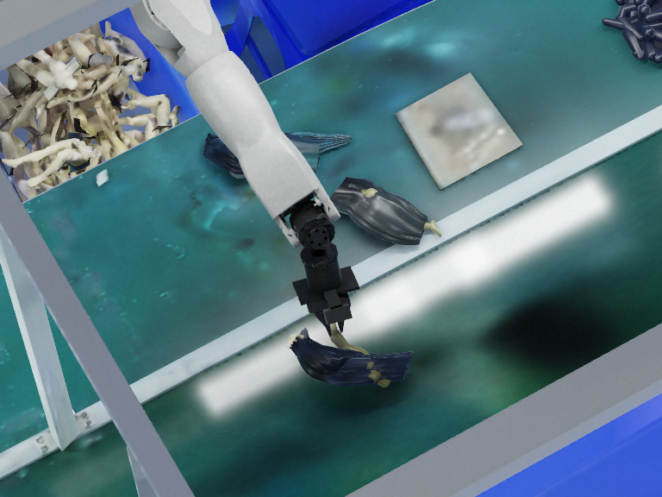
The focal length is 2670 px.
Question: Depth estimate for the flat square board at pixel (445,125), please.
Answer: 15.6 feet

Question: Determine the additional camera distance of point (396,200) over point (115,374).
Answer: 3.6 feet

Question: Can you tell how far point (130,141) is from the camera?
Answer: 16.8 feet

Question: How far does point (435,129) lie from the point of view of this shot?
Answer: 15.6 feet

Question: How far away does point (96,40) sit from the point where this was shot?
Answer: 17.4 feet

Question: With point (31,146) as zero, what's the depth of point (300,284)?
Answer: -2.4 feet

